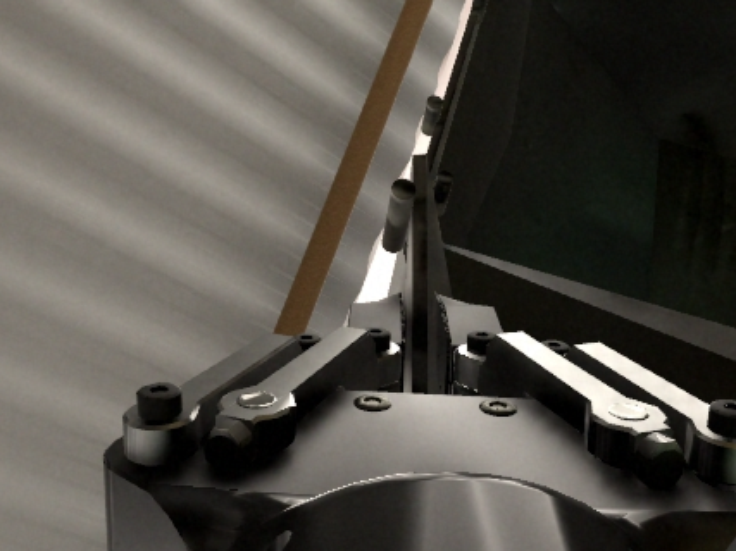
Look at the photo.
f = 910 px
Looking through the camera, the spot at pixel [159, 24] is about 1721 mm away.
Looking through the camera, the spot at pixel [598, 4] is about 620 mm away.
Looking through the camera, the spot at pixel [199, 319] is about 1742 mm away.
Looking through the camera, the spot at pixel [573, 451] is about 130 mm away.
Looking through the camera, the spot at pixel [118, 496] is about 120 mm away.
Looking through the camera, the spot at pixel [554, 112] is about 608 mm away.
